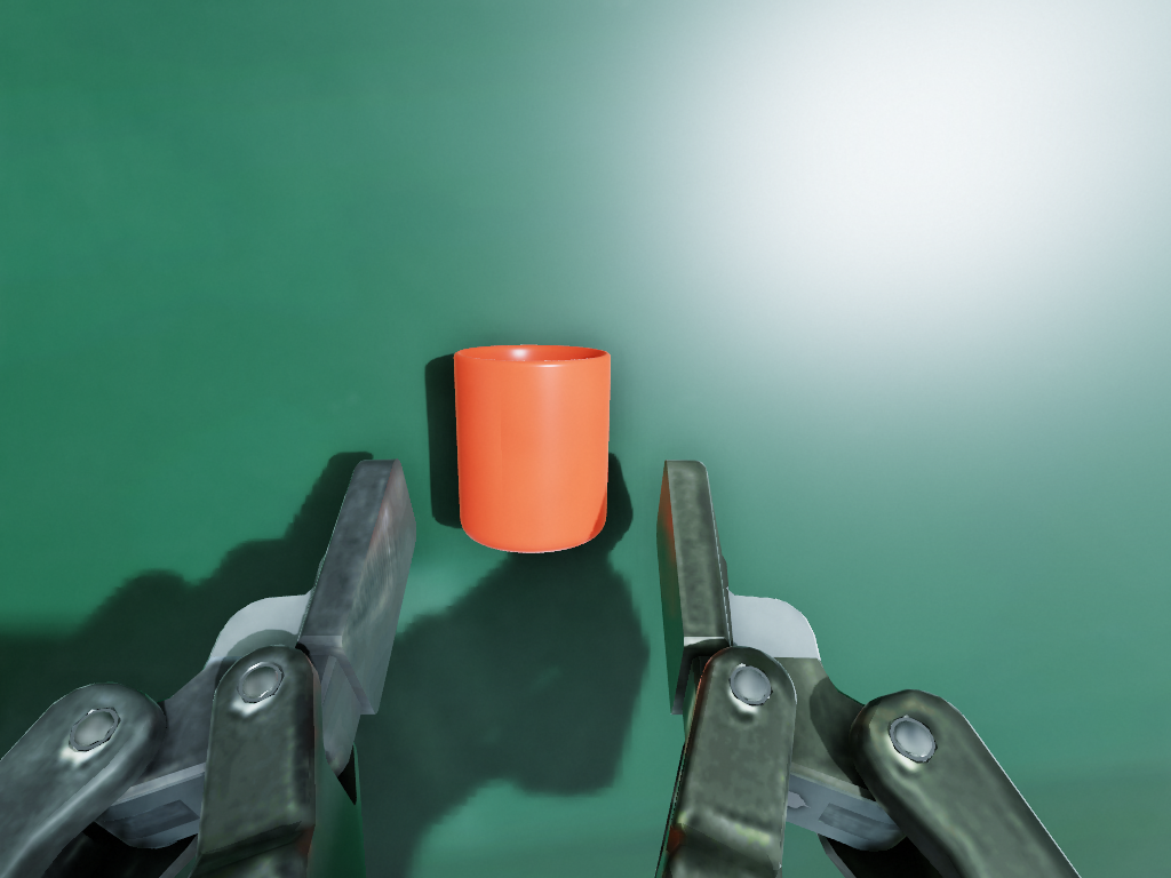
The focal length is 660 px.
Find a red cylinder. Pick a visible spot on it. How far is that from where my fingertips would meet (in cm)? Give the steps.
Where the fingertips would meet: pixel (533, 484), depth ≈ 12.5 cm
Red cylinder: pixel (557, 489), depth ≈ 11.7 cm
Ahead = object depth - fingertip depth = 11.7 - 12.5 = -0.8 cm
Right of the fingertips ≈ 0.5 cm
Down from the fingertips ≈ 0.0 cm
Distance = sqrt(ahead^2 + right^2 + down^2) = sqrt((-0.8)^2 + 0.5^2 + 0.0^2) = 0.9 cm
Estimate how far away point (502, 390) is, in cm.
11.3
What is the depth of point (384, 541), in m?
0.109
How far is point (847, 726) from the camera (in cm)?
8.4
